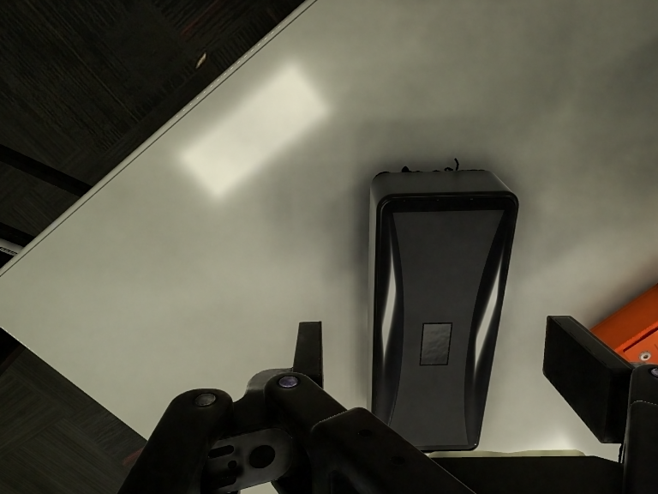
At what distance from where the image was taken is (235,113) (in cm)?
17.2

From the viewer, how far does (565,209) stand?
0.616ft

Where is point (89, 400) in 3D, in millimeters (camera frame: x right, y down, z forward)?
(-834, 533, 1653)

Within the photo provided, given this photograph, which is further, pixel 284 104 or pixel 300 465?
pixel 284 104

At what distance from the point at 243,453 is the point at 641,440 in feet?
0.254

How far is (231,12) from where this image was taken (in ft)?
3.653

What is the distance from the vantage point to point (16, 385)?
1626 millimetres

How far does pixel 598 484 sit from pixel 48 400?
1943 mm

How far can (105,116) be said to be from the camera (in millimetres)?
1222

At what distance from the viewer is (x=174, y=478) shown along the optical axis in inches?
3.24

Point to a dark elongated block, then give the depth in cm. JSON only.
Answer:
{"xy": [424, 228], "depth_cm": 16.1}

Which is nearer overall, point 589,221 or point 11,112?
point 589,221

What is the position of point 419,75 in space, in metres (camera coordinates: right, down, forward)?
(0.032, -0.060, 0.166)

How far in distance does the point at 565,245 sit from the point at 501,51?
0.272ft

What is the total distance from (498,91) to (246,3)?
3.599ft

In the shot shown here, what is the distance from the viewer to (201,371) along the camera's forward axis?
0.226 meters

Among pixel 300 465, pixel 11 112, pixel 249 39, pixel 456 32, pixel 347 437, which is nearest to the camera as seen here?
pixel 347 437

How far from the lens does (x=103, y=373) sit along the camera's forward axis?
226mm
